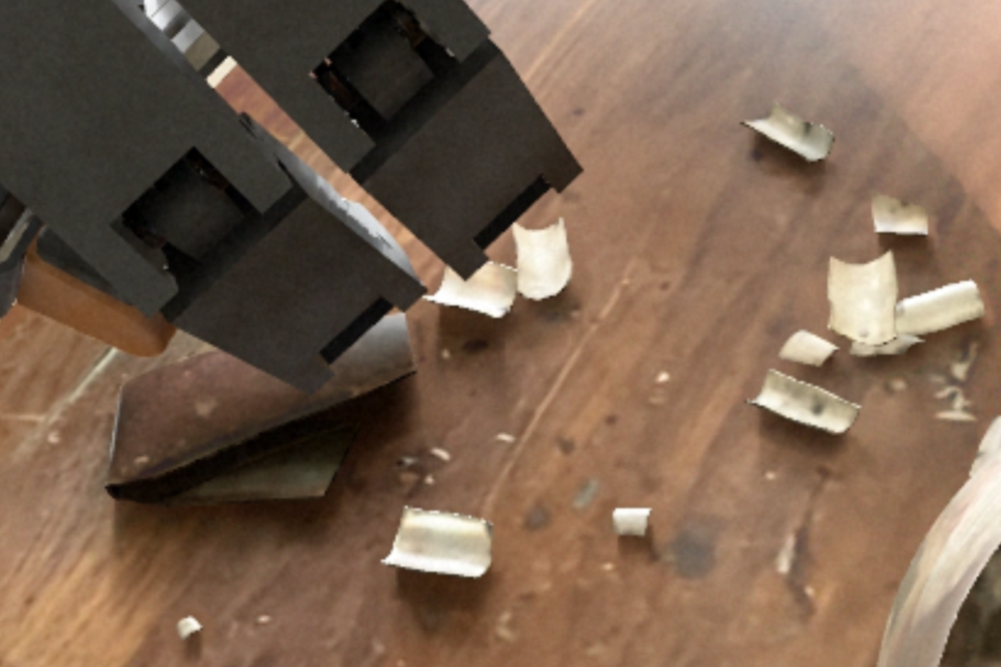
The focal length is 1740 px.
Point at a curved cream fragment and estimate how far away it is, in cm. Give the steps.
Position in the image: (816, 406)
Edge pixels: (761, 387), (851, 422)
Apparent span = √((851 - 761)² + (422 - 387)²) = 97 px
Real span ≈ 1.7 cm
Depth = focal length · real span / apparent span = 1740 · 1.7 / 97 = 30.5 cm
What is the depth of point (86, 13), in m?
0.201
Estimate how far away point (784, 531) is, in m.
0.291
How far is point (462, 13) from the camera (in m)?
0.211
